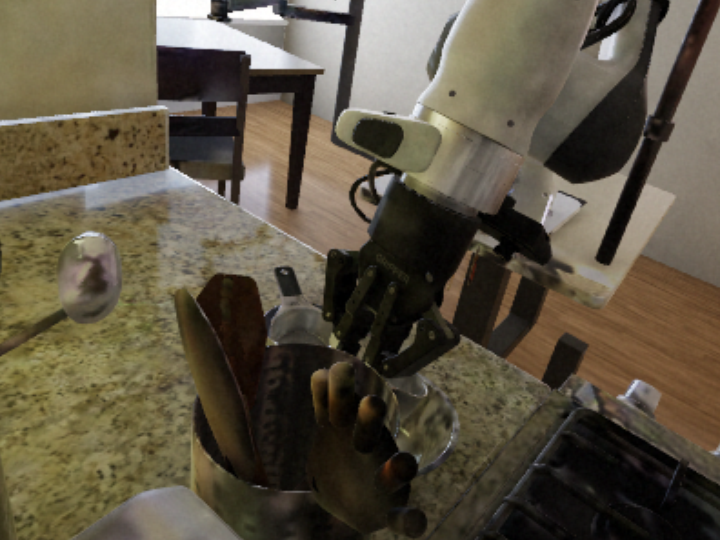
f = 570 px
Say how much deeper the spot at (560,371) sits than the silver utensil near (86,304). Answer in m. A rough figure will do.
1.28
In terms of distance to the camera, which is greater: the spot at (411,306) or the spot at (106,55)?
spot at (106,55)
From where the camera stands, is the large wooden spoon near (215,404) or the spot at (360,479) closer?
spot at (360,479)
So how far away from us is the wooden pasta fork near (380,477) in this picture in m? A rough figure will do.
0.20
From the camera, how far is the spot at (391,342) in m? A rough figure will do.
0.43
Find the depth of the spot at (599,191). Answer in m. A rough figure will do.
1.34
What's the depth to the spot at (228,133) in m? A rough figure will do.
2.09
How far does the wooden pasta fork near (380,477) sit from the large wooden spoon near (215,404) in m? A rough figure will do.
0.10
